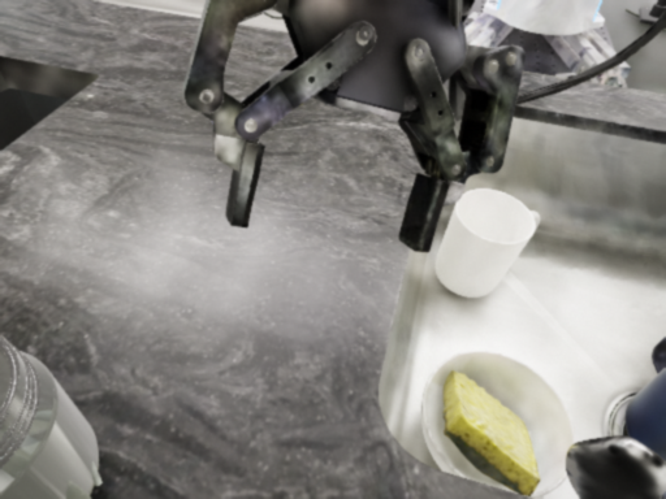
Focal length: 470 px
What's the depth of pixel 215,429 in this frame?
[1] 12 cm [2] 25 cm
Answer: [2]
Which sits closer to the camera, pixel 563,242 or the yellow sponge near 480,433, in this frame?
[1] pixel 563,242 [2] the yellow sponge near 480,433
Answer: [2]
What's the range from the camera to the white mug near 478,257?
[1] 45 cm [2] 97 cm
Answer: [1]
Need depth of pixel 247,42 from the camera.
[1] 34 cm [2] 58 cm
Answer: [2]
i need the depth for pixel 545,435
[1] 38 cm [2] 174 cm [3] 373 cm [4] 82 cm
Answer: [1]
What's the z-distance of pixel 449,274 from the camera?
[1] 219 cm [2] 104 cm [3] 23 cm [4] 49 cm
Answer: [4]
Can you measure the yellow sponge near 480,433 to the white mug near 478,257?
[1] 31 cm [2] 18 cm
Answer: [2]
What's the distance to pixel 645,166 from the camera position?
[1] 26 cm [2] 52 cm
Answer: [2]
